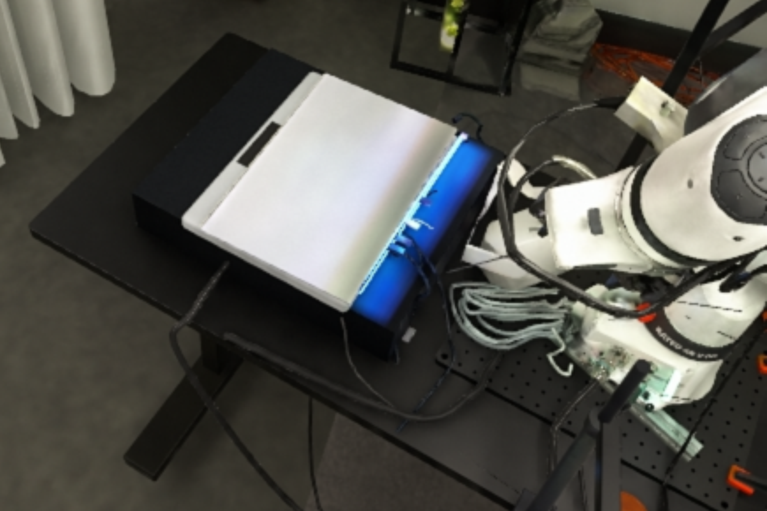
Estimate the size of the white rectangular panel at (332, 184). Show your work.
Physical span ≈ 31.4 cm
Endpoints: (250, 141), (417, 230)
Span in the image = sqrt((417 - 250)^2 + (230 - 141)^2) = 189 px
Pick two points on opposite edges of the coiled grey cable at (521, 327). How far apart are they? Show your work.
Physical span ≈ 15.4 cm
Endpoints: (458, 323), (560, 331)
Span in the image = sqrt((560 - 458)^2 + (331 - 323)^2) = 102 px
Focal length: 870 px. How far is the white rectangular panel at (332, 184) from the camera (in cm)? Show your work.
Depth = focal length * physical span / span in the image = 870 * 31.4 / 189 = 144.5 cm
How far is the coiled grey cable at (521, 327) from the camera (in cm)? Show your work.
Depth = focal length * physical span / span in the image = 870 * 15.4 / 102 = 131.4 cm
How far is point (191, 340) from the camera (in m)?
2.255
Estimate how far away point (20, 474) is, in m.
2.012
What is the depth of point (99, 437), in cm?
207.8
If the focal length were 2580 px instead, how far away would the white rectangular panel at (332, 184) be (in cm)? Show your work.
Depth = focal length * physical span / span in the image = 2580 * 31.4 / 189 = 428.6 cm
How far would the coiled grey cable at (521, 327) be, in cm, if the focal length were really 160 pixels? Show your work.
Depth = focal length * physical span / span in the image = 160 * 15.4 / 102 = 24.2 cm
